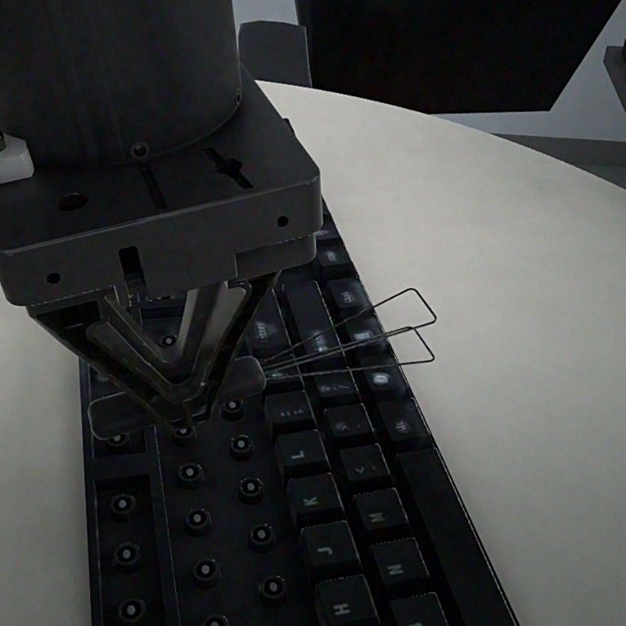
**Question:** What distance separates the surface at (x=106, y=529) from the camera in cm? Number only.
**Answer:** 27.4

**Question:** does the surface at (x=342, y=474) sit closer to the lens than the surface at (x=272, y=42) does
Yes or no?
**Answer:** yes

**Question:** What's the spatial distance between the surface at (x=141, y=447) and the surface at (x=540, y=83) in cm? Number only.
**Answer:** 91.6

**Question:** For the surface at (x=540, y=83) and the surface at (x=141, y=447), whose distance to the camera is larger?
**Answer:** surface at (x=540, y=83)

**Question:** The surface at (x=434, y=298): more than 56 cm from the lens or not? Yes or no?
**Answer:** no

**Question:** Estimate how far from the lens the surface at (x=270, y=300) is. In cm, please. Number only.
**Answer:** 34.6

**Question:** Estimate how far the surface at (x=434, y=298) lies from the surface at (x=342, y=474) in the physical scene. In cm, please. Number only.
**Answer:** 13.3

